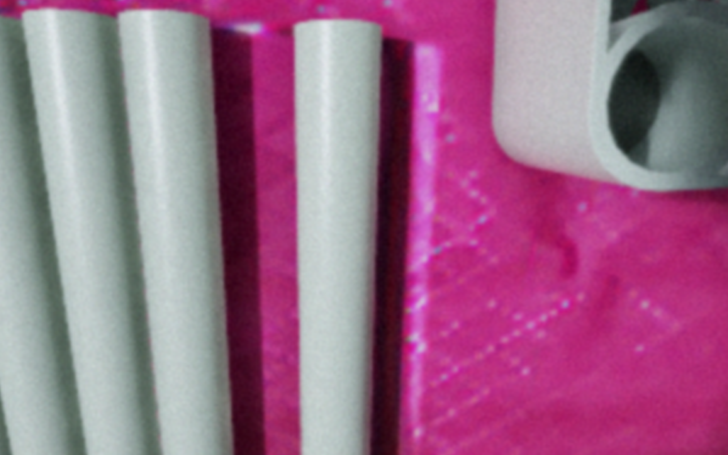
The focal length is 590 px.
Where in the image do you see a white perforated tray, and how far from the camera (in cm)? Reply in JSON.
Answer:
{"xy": [692, 74], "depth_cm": 10.1}

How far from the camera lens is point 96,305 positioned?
0.124 m

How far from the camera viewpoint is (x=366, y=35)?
0.395ft

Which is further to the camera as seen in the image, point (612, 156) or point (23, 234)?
point (23, 234)

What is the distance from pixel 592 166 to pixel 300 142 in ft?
0.191

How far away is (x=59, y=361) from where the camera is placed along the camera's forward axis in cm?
13.0

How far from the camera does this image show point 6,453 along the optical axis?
0.133 m

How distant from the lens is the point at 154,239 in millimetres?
123

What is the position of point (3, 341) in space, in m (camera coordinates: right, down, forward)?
(-0.080, 0.026, 0.124)

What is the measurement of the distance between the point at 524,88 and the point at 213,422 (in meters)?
0.098

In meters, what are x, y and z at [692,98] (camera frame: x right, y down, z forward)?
(0.053, -0.020, 0.102)

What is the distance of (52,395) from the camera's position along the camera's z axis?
0.421 ft

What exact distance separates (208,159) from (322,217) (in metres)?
0.027

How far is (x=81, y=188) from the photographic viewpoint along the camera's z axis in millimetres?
120

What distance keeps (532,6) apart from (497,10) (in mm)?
23

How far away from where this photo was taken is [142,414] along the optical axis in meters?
0.132

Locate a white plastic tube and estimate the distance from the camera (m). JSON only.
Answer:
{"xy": [320, 64], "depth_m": 0.119}
